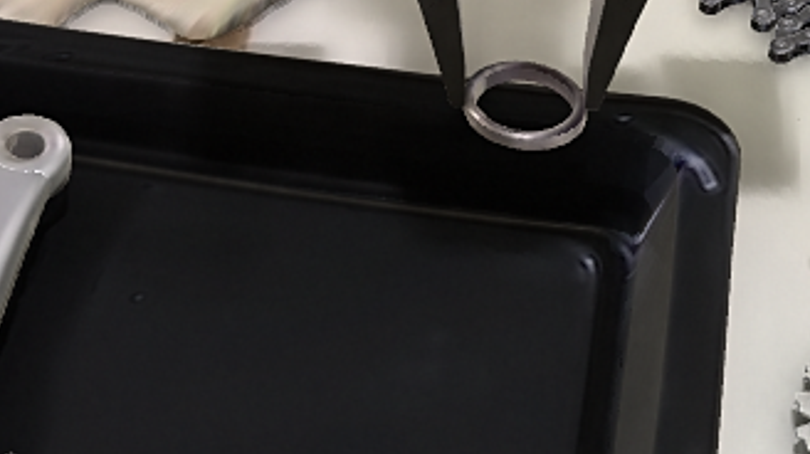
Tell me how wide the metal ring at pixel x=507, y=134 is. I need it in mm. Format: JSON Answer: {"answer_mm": 36}
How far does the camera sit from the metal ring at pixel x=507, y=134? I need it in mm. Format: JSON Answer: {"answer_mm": 573}
